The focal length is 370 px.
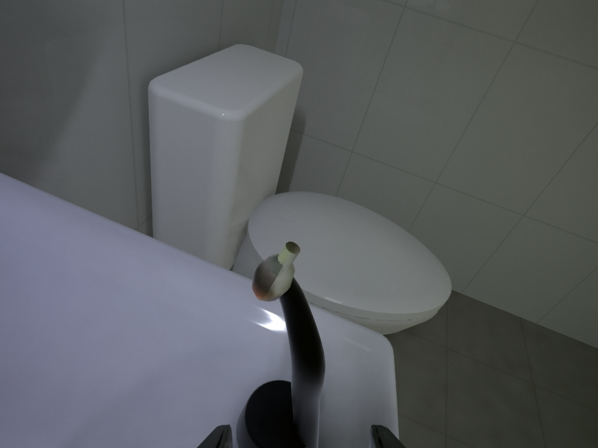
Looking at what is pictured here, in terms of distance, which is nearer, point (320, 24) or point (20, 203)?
point (20, 203)

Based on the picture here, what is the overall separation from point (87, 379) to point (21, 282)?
0.09m

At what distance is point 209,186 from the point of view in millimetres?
678

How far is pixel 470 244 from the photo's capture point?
4.448 feet

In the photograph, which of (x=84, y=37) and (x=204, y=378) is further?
(x=84, y=37)

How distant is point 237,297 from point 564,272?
1427 mm

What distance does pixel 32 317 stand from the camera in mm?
233

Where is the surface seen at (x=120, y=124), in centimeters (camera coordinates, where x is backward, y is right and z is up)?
(-62.0, -29.9, 16.7)

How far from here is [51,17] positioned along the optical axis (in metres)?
0.43

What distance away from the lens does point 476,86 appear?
106.4 cm

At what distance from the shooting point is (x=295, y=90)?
845 mm

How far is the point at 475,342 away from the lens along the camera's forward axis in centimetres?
131.9

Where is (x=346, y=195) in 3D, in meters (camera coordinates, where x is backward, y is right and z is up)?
(-1.406, 0.179, 0.110)

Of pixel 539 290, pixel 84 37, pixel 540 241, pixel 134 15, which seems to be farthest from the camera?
pixel 539 290

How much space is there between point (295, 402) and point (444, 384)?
1.17 meters

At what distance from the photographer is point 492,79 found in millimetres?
1042

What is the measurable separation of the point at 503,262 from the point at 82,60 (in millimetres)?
1394
